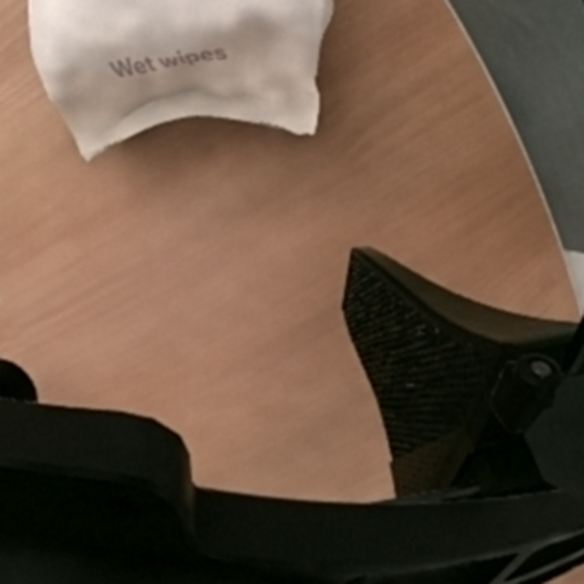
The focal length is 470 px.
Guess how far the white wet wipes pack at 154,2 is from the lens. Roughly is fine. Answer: I'd say 5 in.
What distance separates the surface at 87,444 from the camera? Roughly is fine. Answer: The depth is 1 in.
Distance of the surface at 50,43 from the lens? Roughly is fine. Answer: Depth: 5 in.
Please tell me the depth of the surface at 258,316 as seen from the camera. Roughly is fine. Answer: Close to 9 in.
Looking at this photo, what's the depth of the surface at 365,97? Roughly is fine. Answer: Approximately 8 in.
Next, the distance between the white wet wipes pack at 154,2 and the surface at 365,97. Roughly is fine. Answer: ~4 in
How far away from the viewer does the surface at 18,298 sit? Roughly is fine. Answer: 9 in from the camera.
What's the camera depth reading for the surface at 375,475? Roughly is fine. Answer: 10 in.
